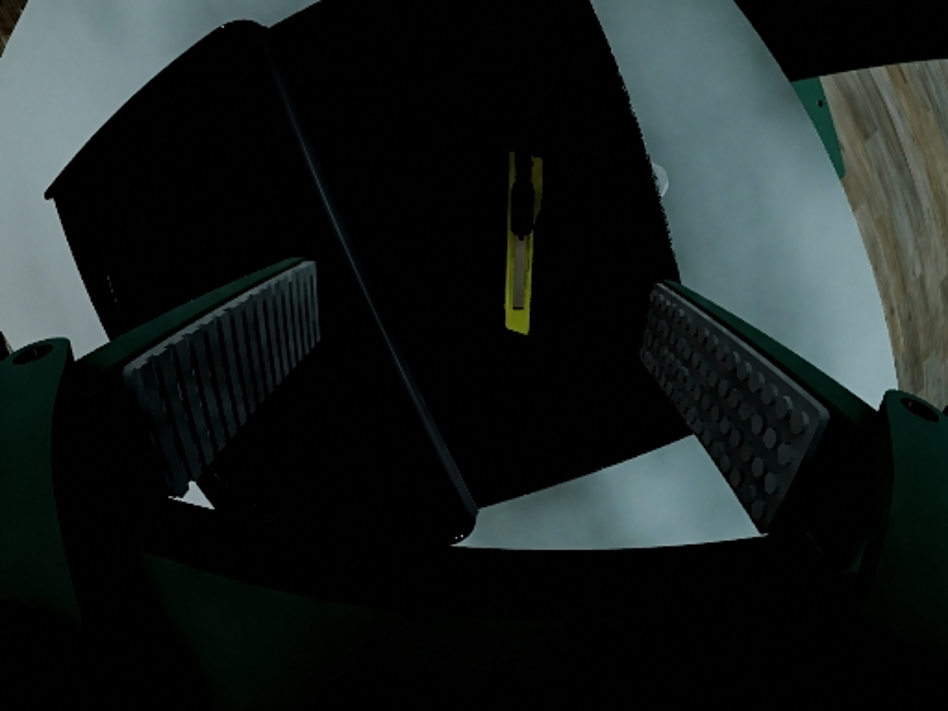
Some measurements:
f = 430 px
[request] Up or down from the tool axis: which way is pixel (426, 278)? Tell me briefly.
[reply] Go down.
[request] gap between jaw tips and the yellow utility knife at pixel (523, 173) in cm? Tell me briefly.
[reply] approx 10.3 cm
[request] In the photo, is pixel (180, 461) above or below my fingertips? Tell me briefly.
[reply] In the photo, pixel (180, 461) is below the fingertips.
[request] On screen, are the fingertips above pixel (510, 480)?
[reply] Yes.
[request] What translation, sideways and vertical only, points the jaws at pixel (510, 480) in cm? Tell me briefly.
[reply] Translate 1.5 cm right and 11.3 cm down.
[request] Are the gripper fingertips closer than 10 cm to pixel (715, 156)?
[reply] no
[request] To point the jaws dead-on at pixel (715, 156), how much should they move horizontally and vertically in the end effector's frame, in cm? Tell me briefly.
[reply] Go 12.7 cm right and 5.6 cm up.
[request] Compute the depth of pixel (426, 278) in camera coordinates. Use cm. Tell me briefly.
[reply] Looks like 22.0 cm.
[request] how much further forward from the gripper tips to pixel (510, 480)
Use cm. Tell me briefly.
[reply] Pixel (510, 480) is 5.7 cm ahead.
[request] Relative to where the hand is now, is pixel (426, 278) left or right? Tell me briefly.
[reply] Hmm, left.
